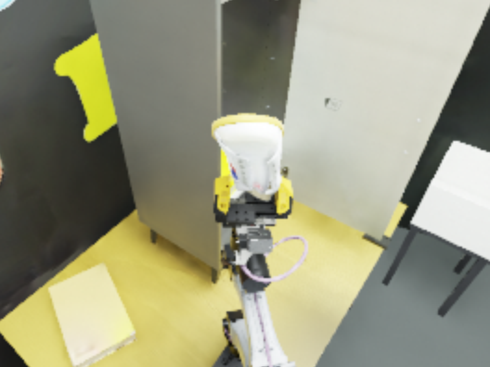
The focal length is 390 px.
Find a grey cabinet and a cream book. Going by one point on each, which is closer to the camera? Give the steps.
Grey cabinet: at (386, 78), depth ≈ 88.4 cm
Cream book: at (91, 317), depth ≈ 110.3 cm
Depths: 88.4 < 110.3
Closer to the camera: grey cabinet
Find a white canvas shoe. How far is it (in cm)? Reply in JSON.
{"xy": [242, 151], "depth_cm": 52.5}
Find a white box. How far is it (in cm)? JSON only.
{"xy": [472, 184], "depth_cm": 178.6}
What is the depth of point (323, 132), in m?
1.07
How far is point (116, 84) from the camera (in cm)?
90.5
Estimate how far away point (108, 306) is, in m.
1.13
